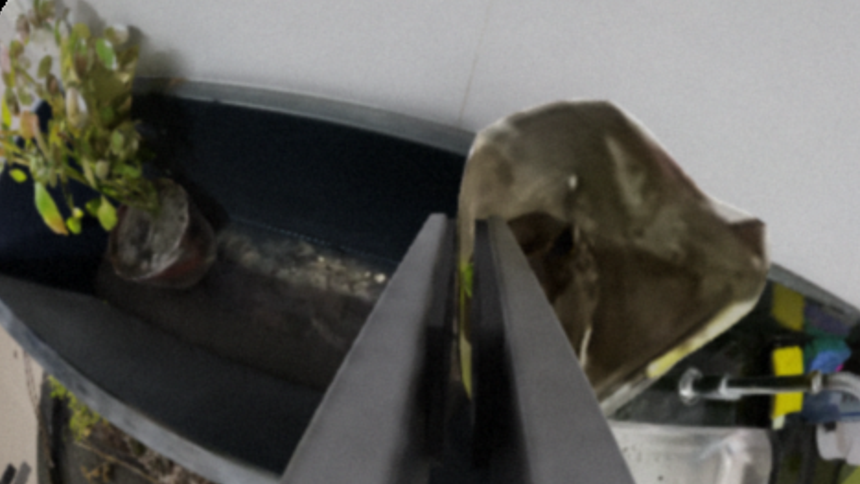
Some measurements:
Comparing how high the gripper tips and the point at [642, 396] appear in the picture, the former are higher.
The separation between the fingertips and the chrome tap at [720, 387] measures 16.0in.
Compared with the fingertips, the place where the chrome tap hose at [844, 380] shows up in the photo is lower.
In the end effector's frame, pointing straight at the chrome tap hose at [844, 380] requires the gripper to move down.
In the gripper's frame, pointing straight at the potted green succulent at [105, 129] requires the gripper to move up.
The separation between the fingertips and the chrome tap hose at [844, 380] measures 13.9in.
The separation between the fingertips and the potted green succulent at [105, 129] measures 10.7in.
